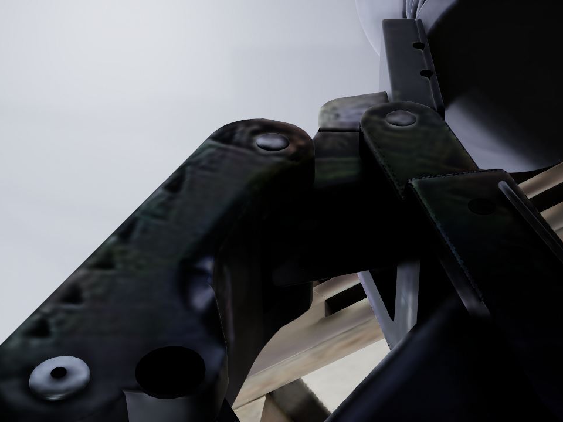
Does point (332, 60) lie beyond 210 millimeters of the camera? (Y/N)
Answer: Y
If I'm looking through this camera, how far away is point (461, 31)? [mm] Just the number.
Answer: 153
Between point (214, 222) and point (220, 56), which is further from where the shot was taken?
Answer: point (220, 56)
